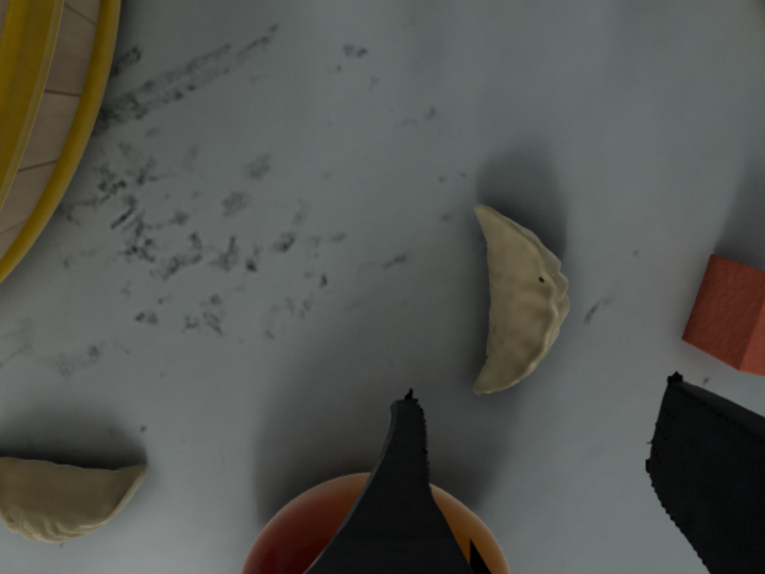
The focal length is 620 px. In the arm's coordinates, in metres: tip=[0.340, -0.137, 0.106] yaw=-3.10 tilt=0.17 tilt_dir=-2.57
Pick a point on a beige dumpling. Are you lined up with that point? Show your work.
Beige dumpling: at (543, 295)
Going straight down, the gripper lands at: (437, 319)
Offset right in the picture ≈ 0.022 m
Offset up in the picture ≈ 0.013 m
Picture right, in the arm's axes = (cos(yaw), sin(yaw)) = (cos(-3.10), sin(-3.10)) = (-0.999, -0.042)
Picture up, in the arm's axes = (-sin(yaw), cos(yaw)) = (0.042, -0.999)
Move = offset right * picture right + offset up * picture up = 0.022 * (-0.999, -0.042) + 0.013 * (0.042, -0.999) = (-0.021, -0.014) m
Goal = tip + move = (0.340, -0.137) + (-0.021, -0.014) = (0.319, -0.151) m
Distance to move = sqrt((-0.021)^2 + (-0.014)^2) = 0.025 m
Lined up (within 0.02 m)? 0.025 >= 0.02, so no
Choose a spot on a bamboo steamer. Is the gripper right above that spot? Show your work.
Bamboo steamer: at (32, 82)
Going straight down, the gripper lands at: (437, 319)
Offset right in the picture ≈ -0.097 m
Offset up in the picture ≈ 0.070 m
Picture right, in the arm's axes = (cos(yaw), sin(yaw)) = (cos(-3.10), sin(-3.10)) = (-0.999, -0.042)
Picture up, in the arm's axes = (-sin(yaw), cos(yaw)) = (0.042, -0.999)
Move = offset right * picture right + offset up * picture up = -0.097 * (-0.999, -0.042) + 0.070 * (0.042, -0.999) = (0.100, -0.066) m
Goal = tip + move = (0.340, -0.137) + (0.100, -0.066) = (0.440, -0.203) m
Distance to move = sqrt(0.100^2 + (-0.066)^2) = 0.120 m
Lined up (within 0.02 m)? 0.120 >= 0.02, so no
